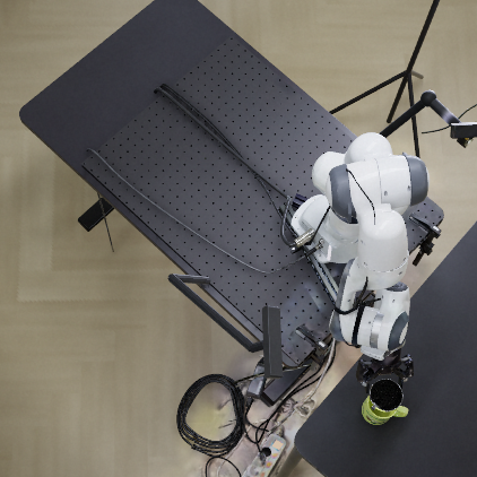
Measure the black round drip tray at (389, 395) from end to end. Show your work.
Real size ≈ 9.0 cm
Edges: (369, 395), (403, 395)
Size in the image = 403 - 369 = 34 px
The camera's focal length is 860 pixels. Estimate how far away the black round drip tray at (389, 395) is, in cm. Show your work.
Depth = focal length × real size / size in the image = 860 × 9.0 / 34 = 227.6 cm
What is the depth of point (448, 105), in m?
3.565
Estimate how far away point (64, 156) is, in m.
2.573
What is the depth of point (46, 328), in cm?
319.3
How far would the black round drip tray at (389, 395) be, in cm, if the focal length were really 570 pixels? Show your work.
Depth = focal length × real size / size in the image = 570 × 9.0 / 34 = 150.9 cm
